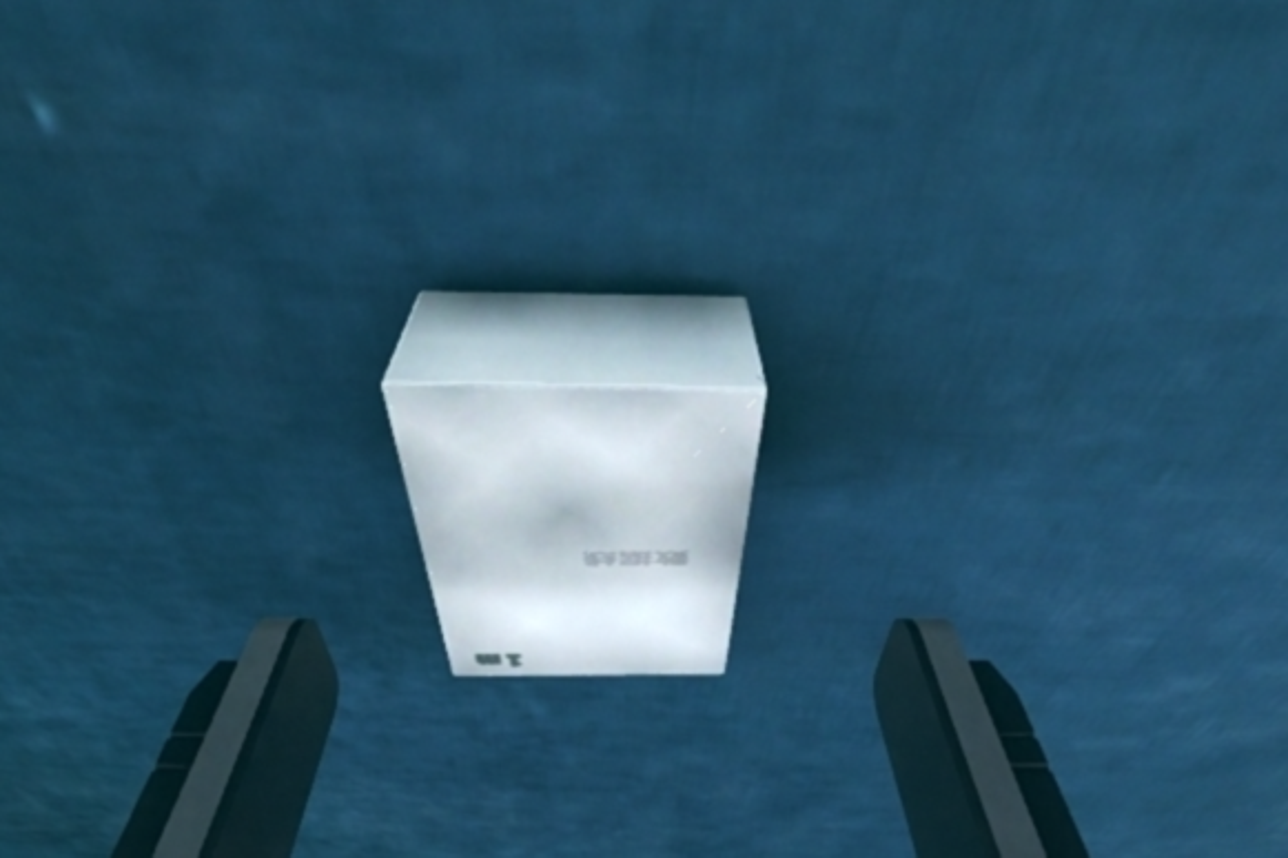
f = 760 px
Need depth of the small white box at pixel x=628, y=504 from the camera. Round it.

5 in

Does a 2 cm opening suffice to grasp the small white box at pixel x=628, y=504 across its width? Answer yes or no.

no

